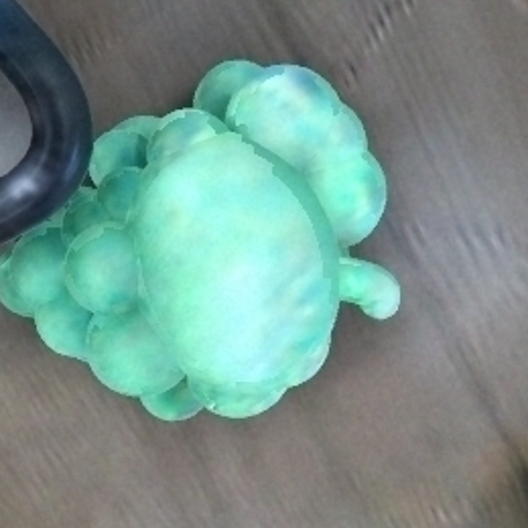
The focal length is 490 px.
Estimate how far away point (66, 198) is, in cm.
7.1
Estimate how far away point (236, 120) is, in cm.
8.0
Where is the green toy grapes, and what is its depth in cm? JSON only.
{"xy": [230, 303], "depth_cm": 7.0}
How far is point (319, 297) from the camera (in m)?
0.076
